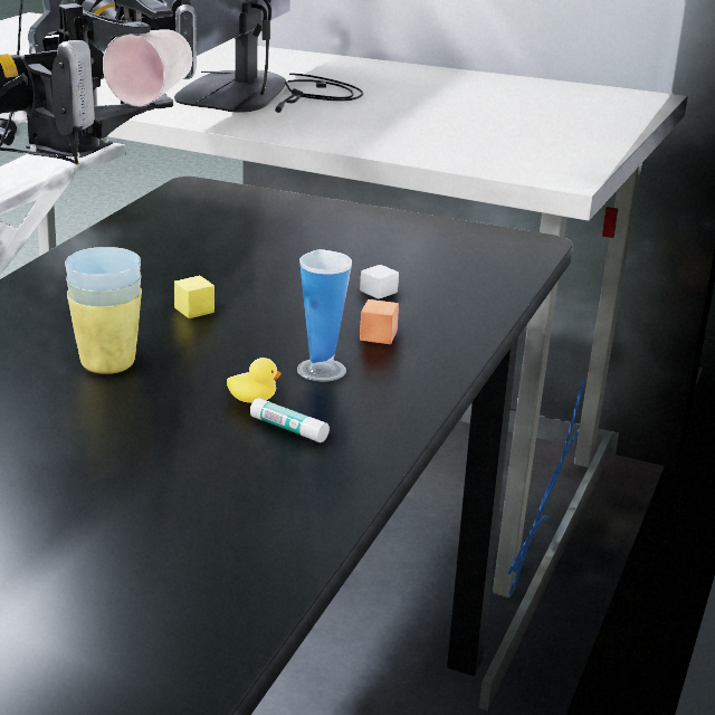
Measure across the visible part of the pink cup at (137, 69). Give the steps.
Physical size ≈ 9.8 cm
Opposite edges: (104, 75), (192, 61)
Apparent size = √((192 - 104)² + (75 - 61)²) = 89 px
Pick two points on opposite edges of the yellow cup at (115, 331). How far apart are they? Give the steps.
Physical size ≈ 6.5 cm
Opposite edges: (75, 333), (138, 330)
Apparent size = √((138 - 75)² + (333 - 330)²) = 63 px
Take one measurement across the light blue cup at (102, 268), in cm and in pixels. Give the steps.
Physical size ≈ 7.3 cm
Opposite edges: (65, 268), (139, 268)
Apparent size = 139 - 65 = 74 px
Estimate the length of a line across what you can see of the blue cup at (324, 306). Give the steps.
Physical size ≈ 13.5 cm
Opposite edges: (322, 381), (326, 250)
Apparent size = √((326 - 322)² + (381 - 250)²) = 131 px
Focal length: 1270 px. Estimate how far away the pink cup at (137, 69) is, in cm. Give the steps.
Distance = focal length × physical size / apparent size = 1270 × 9.8 / 89 = 139.8 cm
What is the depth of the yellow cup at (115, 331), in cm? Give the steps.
Distance = focal length × physical size / apparent size = 1270 × 6.5 / 63 = 131.0 cm
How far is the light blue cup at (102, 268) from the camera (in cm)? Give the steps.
Distance = focal length × physical size / apparent size = 1270 × 7.3 / 74 = 125.3 cm
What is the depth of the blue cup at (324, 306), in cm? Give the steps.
Distance = focal length × physical size / apparent size = 1270 × 13.5 / 131 = 130.9 cm
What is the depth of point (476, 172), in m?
1.785
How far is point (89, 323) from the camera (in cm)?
128.6
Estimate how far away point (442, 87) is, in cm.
220.2
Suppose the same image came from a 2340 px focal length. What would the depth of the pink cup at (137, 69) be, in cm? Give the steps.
Distance = focal length × physical size / apparent size = 2340 × 9.8 / 89 = 257.7 cm
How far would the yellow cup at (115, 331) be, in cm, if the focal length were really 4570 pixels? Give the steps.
Distance = focal length × physical size / apparent size = 4570 × 6.5 / 63 = 471.5 cm
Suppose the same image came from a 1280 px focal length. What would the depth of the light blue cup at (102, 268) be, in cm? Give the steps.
Distance = focal length × physical size / apparent size = 1280 × 7.3 / 74 = 126.3 cm
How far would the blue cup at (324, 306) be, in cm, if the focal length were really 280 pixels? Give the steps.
Distance = focal length × physical size / apparent size = 280 × 13.5 / 131 = 28.9 cm
